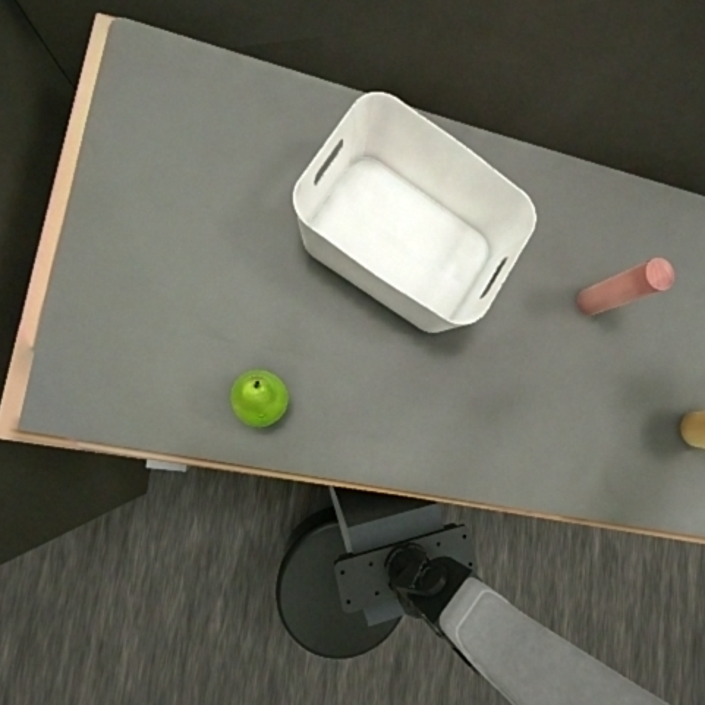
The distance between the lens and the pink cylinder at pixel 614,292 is 18.3 in.
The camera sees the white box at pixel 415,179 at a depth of 20.1 in.
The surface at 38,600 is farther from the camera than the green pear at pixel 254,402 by 22.4 in.
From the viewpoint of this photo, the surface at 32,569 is 36.6 in away.
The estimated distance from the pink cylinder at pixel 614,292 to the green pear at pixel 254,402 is 20.8 in.
